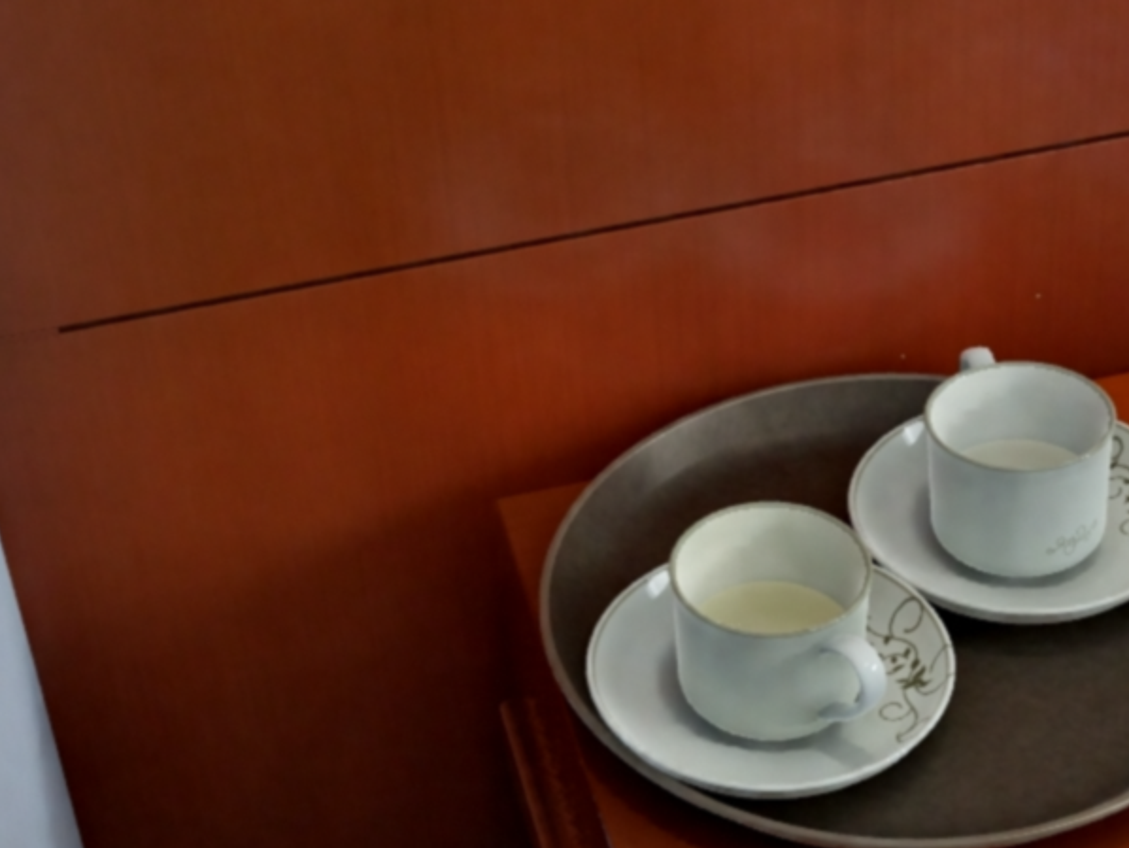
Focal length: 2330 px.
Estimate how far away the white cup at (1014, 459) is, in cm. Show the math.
Physical size ≈ 8.7 cm
Edge pixels: (1003, 575), (1025, 362)
Size in pixels = sqrt((1025 - 1003)^2 + (575 - 362)^2) = 214 px
Distance from the camera = focal length * physical size / size in pixels = 2330 * 8.7 / 214 = 94.7 cm
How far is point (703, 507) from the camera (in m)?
0.973
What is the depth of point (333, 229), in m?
0.923
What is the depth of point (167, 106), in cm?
87.9
